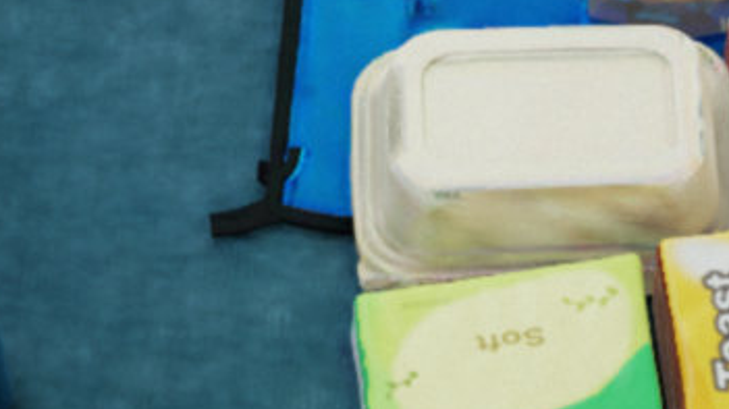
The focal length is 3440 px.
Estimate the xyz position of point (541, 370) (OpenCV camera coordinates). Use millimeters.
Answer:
(80, 75, 1553)

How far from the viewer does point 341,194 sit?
5.488 feet

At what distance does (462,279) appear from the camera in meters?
1.624

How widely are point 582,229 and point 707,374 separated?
0.333ft

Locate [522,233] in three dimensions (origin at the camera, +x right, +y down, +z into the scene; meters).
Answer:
(0.074, 0.014, 1.613)

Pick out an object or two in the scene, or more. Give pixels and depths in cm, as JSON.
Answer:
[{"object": "green tissue pack", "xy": [491, 391], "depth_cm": 155.0}]

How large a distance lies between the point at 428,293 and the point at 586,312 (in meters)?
0.073

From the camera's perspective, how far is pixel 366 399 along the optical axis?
5.095 feet

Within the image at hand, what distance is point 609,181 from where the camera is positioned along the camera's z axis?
1.589 metres

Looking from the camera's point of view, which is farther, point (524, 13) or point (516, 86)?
point (524, 13)

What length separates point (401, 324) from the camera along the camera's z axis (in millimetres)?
1567

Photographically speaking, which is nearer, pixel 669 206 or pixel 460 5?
pixel 669 206

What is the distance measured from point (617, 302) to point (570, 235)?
0.062 meters

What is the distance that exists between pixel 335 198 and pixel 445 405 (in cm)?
16.4

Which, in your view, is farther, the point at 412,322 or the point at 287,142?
the point at 287,142

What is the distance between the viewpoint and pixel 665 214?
160.5 centimetres

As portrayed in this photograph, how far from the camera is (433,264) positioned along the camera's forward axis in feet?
5.333

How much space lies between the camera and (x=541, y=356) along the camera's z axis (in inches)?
61.27
